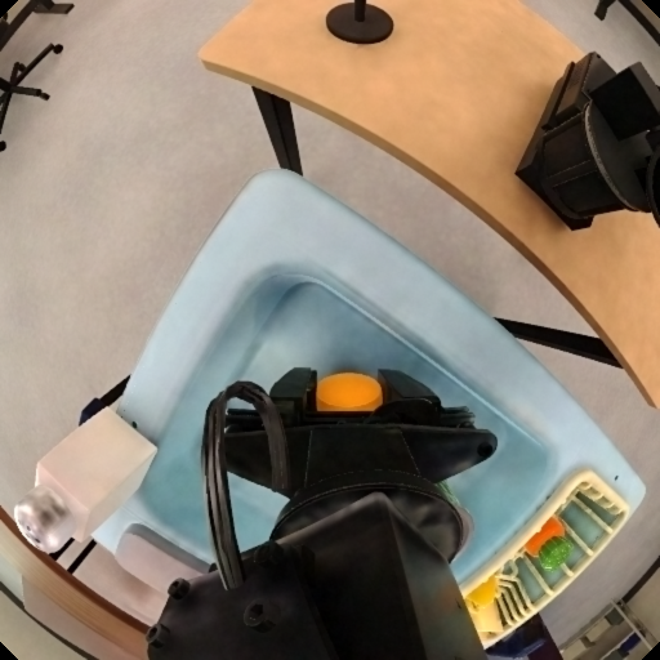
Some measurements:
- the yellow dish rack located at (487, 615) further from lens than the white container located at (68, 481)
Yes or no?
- Yes
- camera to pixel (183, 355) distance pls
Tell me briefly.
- Around 0.127m.
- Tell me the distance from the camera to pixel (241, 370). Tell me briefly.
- Roughly 0.183m.
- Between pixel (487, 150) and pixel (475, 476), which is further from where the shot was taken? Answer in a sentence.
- Pixel (487, 150) is deeper.
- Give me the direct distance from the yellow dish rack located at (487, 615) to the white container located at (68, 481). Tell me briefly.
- Approximately 0.331m.
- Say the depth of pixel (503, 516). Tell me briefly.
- Estimated at 0.156m.
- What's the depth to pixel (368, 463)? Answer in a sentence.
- The depth is 0.073m.
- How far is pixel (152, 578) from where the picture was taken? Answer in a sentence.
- I'd estimate 0.134m.
